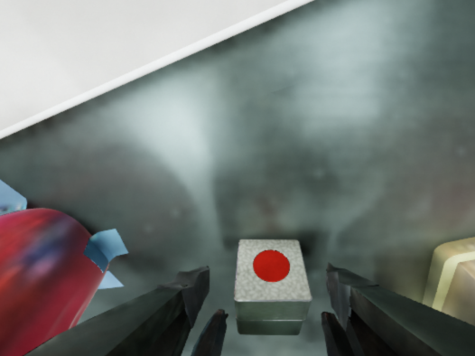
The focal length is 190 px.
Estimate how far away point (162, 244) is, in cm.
12.3
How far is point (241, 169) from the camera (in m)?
0.092
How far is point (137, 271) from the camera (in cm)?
14.1
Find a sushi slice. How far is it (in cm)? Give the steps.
Pixel: (272, 285)
Edges: (235, 280), (307, 280)
Apparent size = 307 − 235 = 72 px
True size ≈ 3.6 cm
Depth = focal length × true size / apparent size = 190 × 3.6 / 72 = 9.5 cm
